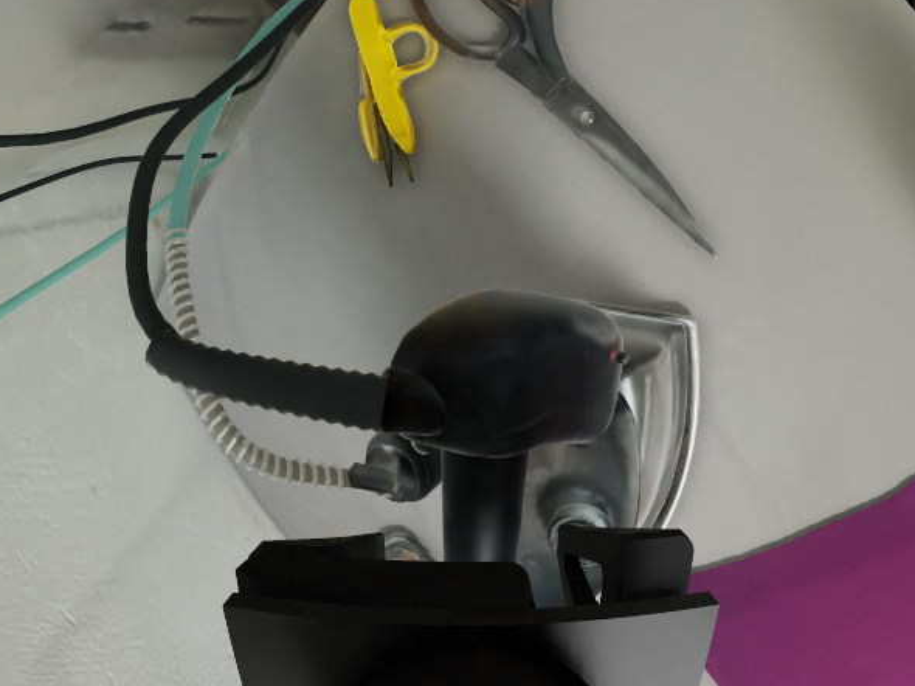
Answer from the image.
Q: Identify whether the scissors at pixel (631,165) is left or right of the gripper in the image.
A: Pretty sure it's right.
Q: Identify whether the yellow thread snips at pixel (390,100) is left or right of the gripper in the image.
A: Pretty sure it's left.
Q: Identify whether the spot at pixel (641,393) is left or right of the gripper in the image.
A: Pretty sure it's right.
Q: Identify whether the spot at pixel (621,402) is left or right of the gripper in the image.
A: Pretty sure it's right.
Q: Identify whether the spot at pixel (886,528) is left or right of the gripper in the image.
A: Pretty sure it's right.
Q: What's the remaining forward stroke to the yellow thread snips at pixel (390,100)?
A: I'd say 0.086 m.
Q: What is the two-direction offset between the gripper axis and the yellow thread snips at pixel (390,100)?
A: The gripper should go 0.045 m to the left and 0.210 m up.
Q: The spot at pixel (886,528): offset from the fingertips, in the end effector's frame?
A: Measured from the fingertips in the gripper's own frame, the spot at pixel (886,528) lies 0.229 m to the right, 0.023 m down and 0.013 m forward.
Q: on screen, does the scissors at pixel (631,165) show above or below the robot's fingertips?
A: In the image, the scissors at pixel (631,165) is above the robot's fingertips.
